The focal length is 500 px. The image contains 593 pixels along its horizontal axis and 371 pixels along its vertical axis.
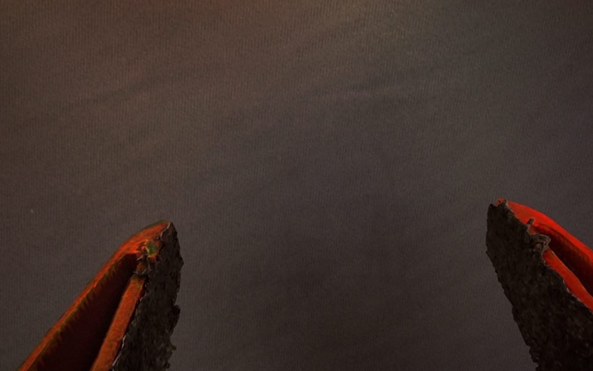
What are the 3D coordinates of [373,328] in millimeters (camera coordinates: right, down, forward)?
(36, 67, 231)

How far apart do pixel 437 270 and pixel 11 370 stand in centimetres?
20.4

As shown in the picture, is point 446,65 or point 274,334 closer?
point 446,65

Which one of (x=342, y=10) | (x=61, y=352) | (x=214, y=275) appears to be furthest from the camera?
(x=214, y=275)

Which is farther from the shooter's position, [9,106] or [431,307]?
[431,307]

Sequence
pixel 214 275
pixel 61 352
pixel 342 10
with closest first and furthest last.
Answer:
pixel 61 352 → pixel 342 10 → pixel 214 275

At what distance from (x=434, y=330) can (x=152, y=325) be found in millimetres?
182

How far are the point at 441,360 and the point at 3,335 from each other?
0.672 feet

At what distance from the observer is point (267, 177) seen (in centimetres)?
21.5

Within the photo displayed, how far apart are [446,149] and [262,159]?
7.9cm

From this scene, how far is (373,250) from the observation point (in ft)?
0.73

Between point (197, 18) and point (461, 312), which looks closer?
point (197, 18)

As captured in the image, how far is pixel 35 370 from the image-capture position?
0.209 feet

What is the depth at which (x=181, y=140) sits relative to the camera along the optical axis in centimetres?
21.1

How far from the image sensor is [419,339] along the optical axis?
0.761 feet

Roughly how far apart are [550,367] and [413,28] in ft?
0.51

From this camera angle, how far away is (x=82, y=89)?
20.6 centimetres

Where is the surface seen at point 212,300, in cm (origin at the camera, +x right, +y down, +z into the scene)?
(-3.9, 5.3, 22.7)

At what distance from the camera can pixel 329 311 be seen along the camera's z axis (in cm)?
22.8

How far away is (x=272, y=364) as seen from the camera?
9.22 inches

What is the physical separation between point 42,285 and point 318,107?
0.15 metres

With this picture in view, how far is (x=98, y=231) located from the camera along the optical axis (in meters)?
0.22

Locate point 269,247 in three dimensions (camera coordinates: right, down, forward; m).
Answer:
(-0.012, 0.027, 0.221)
